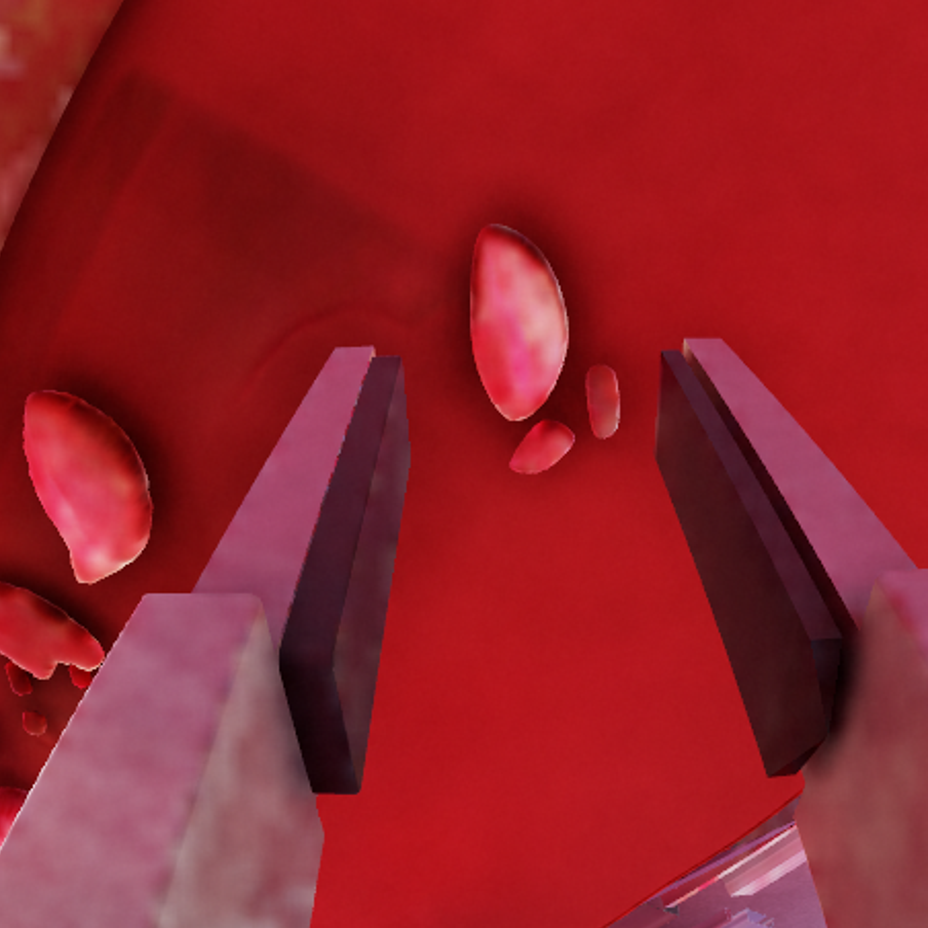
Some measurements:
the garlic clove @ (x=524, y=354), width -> It measures about 1.3 centimeters.
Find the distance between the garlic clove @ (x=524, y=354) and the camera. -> The camera is 10.8 centimeters from the garlic clove @ (x=524, y=354).
